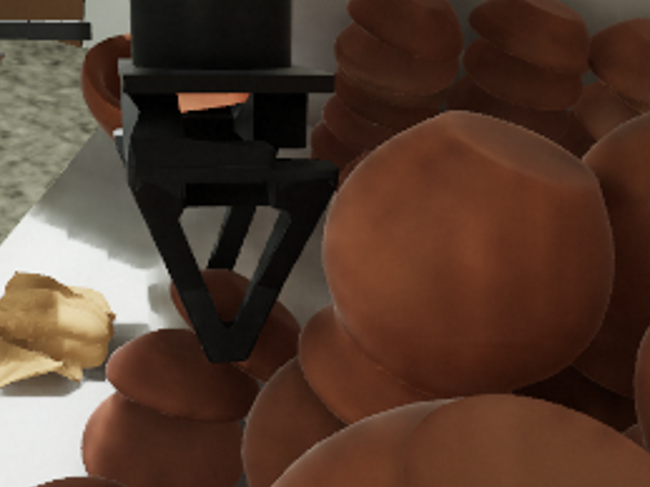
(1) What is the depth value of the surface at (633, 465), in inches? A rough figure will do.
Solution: 6 inches
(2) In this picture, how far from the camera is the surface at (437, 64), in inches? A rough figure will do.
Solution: 18 inches
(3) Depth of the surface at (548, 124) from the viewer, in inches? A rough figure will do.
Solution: 18 inches
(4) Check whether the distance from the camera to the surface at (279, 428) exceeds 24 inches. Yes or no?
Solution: no
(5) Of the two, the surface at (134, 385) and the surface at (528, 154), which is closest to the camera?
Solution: the surface at (528, 154)
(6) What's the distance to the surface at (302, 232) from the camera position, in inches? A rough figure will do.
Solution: 11 inches
